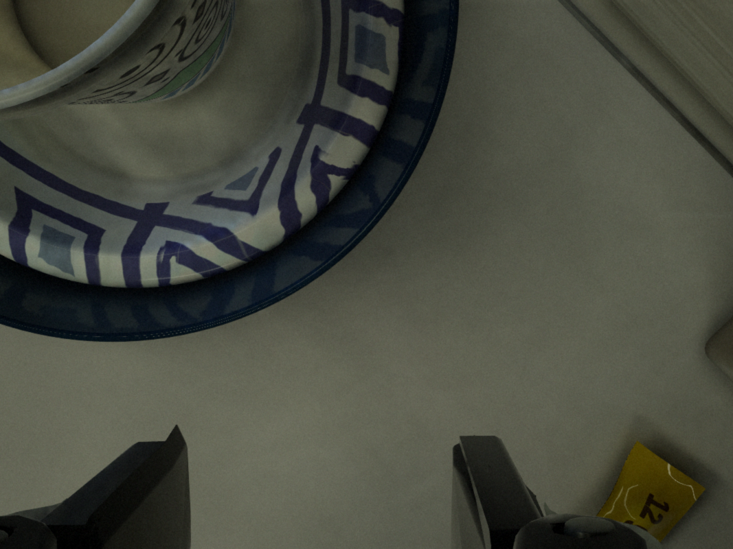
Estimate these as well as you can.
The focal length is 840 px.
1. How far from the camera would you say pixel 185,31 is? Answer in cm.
17.5
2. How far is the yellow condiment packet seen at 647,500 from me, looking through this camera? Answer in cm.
27.8
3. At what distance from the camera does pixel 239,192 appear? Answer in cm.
24.5
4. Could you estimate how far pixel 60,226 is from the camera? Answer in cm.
23.5
